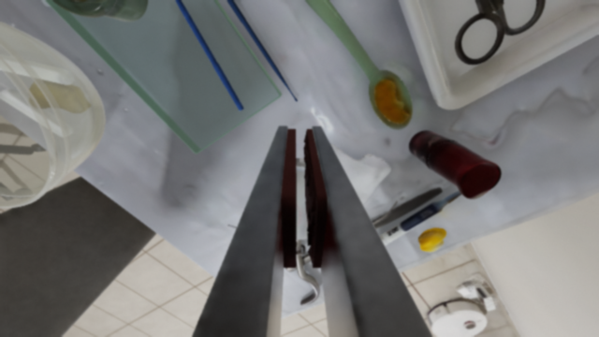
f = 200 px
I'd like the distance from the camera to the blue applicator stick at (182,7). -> From where the picture was taken, the blue applicator stick at (182,7) is about 0.114m away.
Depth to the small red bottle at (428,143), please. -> The distance from the camera to the small red bottle at (428,143) is 0.136m.
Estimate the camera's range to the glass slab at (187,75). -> From where the picture was taken, the glass slab at (187,75) is about 0.132m away.
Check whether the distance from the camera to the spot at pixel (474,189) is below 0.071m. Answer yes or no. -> No
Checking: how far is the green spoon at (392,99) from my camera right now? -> The scene depth at the green spoon at (392,99) is 0.138m.
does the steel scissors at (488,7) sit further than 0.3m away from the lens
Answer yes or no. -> No
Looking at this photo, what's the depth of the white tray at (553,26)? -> The white tray at (553,26) is at a depth of 0.122m.
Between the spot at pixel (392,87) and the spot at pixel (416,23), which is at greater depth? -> Of the spot at pixel (392,87) and the spot at pixel (416,23), the one with the larger depth is the spot at pixel (392,87).
